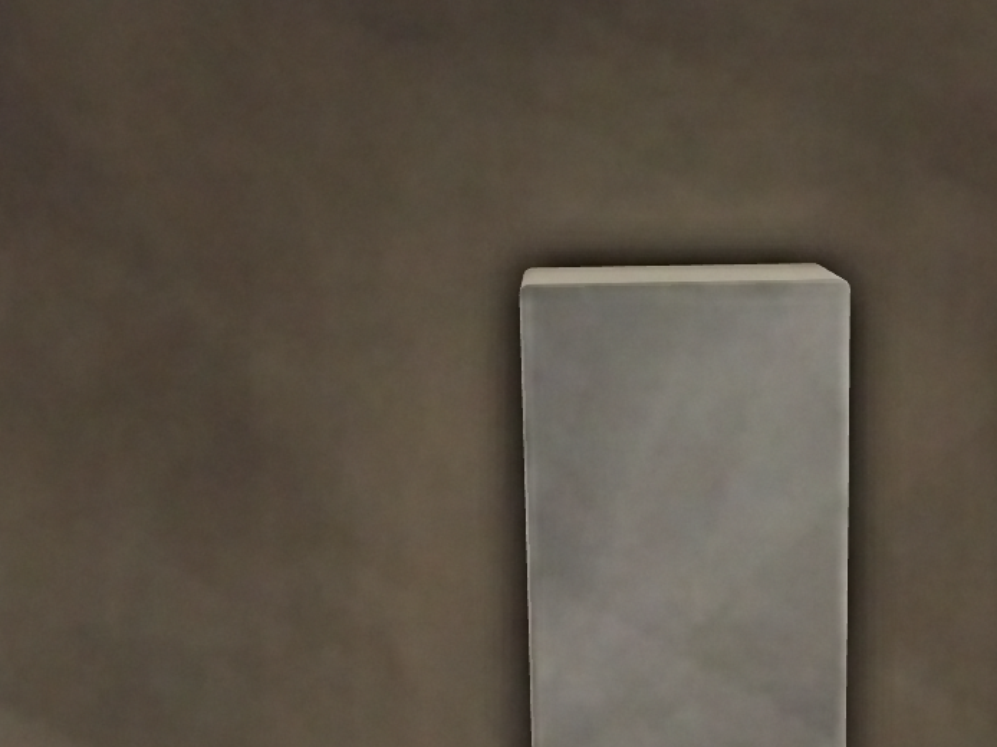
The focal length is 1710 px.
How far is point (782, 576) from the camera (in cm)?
13.7
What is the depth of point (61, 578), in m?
0.154
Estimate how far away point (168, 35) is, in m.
0.142
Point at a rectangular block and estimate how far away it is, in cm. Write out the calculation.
Pixel: (651, 652)
Edge pixels: (529, 650), (845, 650)
Apparent size = 845 - 529 = 316 px
True size: about 2.6 cm
Distance = focal length * true size / apparent size = 1710 * 2.6 / 316 = 14.1 cm
